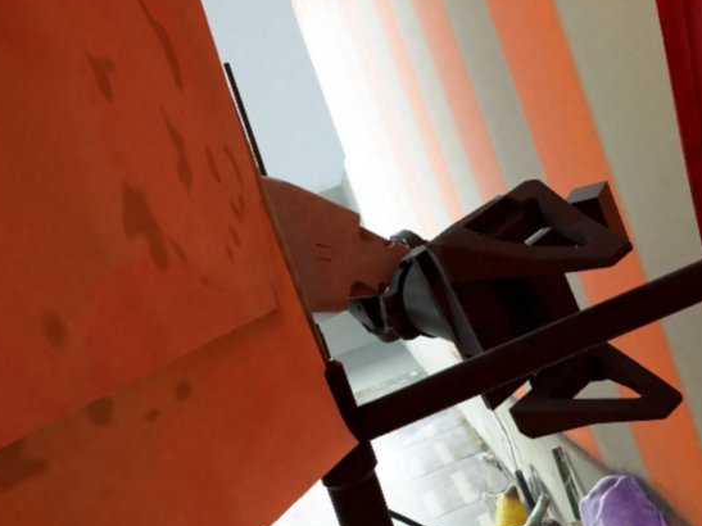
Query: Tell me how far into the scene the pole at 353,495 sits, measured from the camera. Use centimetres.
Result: ~23 cm
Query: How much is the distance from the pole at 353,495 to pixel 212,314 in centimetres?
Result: ~13 cm
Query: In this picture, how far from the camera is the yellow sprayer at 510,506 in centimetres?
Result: ~171 cm
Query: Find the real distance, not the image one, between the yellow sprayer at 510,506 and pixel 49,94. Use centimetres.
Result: ~188 cm
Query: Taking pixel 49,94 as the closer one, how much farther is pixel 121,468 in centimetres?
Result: ~5 cm
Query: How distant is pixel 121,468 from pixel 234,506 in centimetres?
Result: ~4 cm
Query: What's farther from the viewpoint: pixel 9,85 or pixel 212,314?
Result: pixel 212,314
